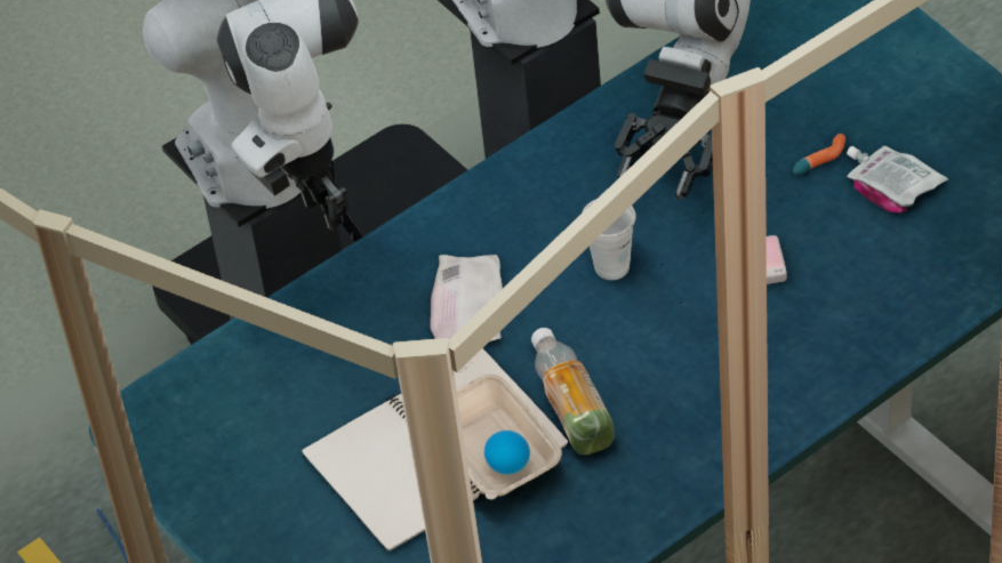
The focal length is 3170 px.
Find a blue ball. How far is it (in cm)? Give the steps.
Pixel: (505, 445)
Endpoints: (483, 452), (529, 452)
Size in pixels = 529 - 483 = 46 px
Actual size ≈ 6.2 cm
Distance = focal length × actual size / size in pixels = 3170 × 6.2 / 46 = 427.3 cm
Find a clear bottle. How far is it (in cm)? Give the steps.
Pixel: (596, 425)
Endpoints: (551, 404), (592, 383)
Size in pixels = √((592 - 551)² + (404 - 383)²) = 46 px
Actual size ≈ 6.5 cm
Distance = focal length × actual size / size in pixels = 3170 × 6.5 / 46 = 447.9 cm
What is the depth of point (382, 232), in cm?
458.1
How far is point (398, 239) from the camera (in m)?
4.57
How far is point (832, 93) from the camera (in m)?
4.71
